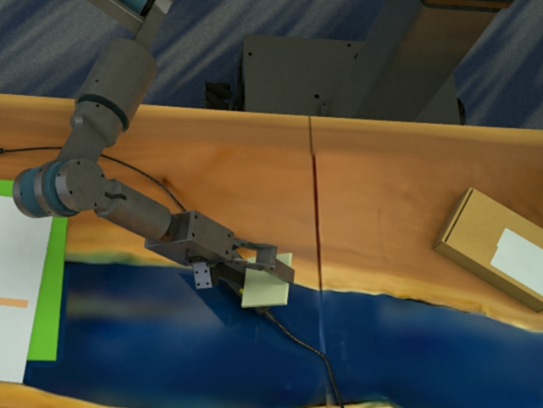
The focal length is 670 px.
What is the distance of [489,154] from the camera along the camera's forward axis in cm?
127.7

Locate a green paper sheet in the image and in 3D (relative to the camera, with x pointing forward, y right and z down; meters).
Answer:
(41,348), at (0.989, -0.354, 0.221)

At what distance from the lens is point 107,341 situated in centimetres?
101.4

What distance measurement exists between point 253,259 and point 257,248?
0.11 m

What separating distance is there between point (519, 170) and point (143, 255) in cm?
70.6

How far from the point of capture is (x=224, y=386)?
102.1 centimetres

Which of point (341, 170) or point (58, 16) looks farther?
point (58, 16)

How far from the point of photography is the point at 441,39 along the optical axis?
1225 mm

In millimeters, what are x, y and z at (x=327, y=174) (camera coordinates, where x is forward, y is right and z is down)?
(1201, 98, -52)

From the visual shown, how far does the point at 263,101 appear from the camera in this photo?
1681 millimetres

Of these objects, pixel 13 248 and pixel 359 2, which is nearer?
pixel 13 248

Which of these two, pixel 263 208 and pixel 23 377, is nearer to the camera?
pixel 23 377

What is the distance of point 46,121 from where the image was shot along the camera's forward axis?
114.2 centimetres

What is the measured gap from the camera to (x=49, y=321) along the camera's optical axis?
1.01m

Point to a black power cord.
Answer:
(341,407)

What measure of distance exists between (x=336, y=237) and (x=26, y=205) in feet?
1.87

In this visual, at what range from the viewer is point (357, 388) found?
105.9 centimetres

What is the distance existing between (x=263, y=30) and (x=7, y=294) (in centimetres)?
140.2

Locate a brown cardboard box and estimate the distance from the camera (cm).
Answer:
[539, 271], 115.1 cm

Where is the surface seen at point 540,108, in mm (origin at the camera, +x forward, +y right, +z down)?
(2235, 850, -298)
